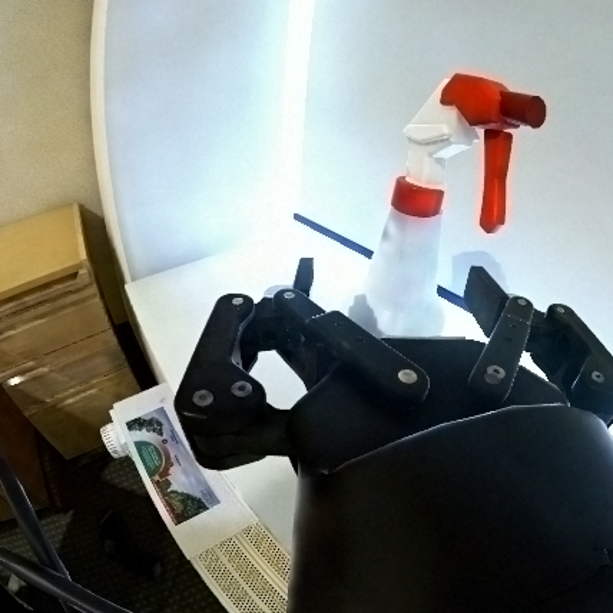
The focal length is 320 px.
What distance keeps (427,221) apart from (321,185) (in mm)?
427

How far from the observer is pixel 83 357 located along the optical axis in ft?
2.402

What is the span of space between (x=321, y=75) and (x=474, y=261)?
40.2cm

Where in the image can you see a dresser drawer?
[42,328]

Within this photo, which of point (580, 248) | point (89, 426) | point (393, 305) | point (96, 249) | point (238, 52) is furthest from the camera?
point (96, 249)

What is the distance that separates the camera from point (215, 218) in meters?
0.551

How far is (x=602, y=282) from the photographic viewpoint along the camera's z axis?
254 millimetres

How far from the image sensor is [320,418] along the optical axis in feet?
0.243

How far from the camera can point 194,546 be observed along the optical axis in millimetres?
332

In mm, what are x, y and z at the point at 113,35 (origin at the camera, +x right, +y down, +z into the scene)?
(-278, -350, 267)

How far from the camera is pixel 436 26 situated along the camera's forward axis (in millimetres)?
271

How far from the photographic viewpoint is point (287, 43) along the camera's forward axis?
43.1cm

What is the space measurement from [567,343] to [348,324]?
98 millimetres

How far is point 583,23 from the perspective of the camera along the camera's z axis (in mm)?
140

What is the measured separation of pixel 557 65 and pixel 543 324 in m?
0.317

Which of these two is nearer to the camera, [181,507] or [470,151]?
[470,151]

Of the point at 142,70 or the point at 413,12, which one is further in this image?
the point at 142,70

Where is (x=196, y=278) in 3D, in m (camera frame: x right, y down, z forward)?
(-0.187, -0.043, 0.524)
